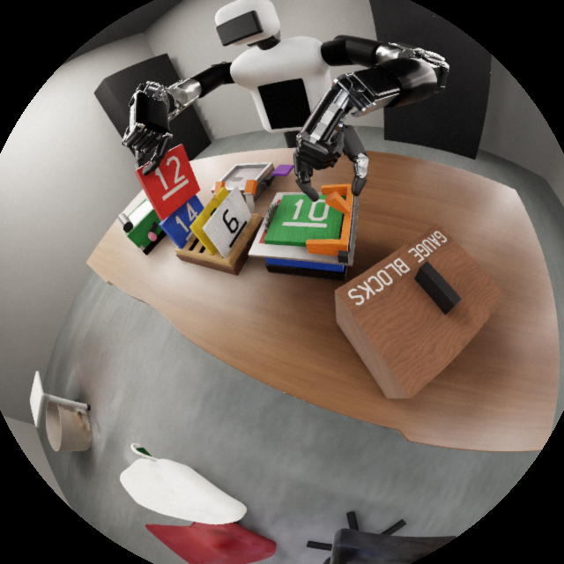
How much distance separates the camera from the saw @ (321, 261)? Reply in plain English. In this image, the depth of the saw @ (321, 261) is roughly 288 mm.
How far is the spot at (122, 401) from where the picture was taken? Reply in plain English. The camera is separated from the spot at (122, 401) by 1093 mm.
From where this photo was taken, how far away is the brown wooden box @ (428, 283)? Reply in plain English. The distance between the lens and the brown wooden box @ (428, 283) is 188 mm.
Of the two, the red gauge @ (171, 192) and the spot at (409, 451), which one is farther back? Reply in plain English. Of the red gauge @ (171, 192) and the spot at (409, 451), the more remote from the camera is the spot at (409, 451).
At what distance from the camera does the white gauge @ (220, 229) appear? Reply in plain English. The z-distance from the camera to the white gauge @ (220, 229) is 361 mm.
